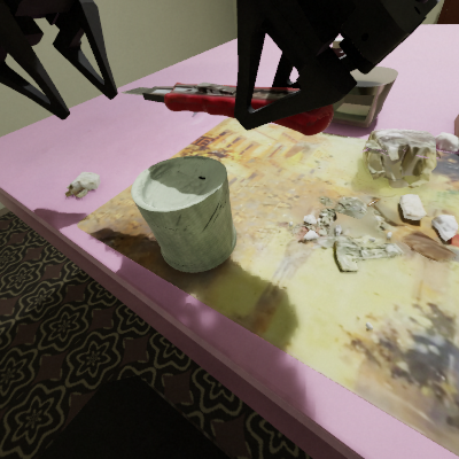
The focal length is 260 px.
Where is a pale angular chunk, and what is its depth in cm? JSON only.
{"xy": [91, 181], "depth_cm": 36.5}
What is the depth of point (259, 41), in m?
0.134
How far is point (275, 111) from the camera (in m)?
0.152
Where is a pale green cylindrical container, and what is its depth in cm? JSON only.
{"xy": [164, 200], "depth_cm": 21.3}
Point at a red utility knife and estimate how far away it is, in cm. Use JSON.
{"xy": [209, 96], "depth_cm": 19.8}
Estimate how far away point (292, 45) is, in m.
0.112
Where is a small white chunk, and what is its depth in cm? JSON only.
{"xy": [445, 227], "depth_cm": 24.1}
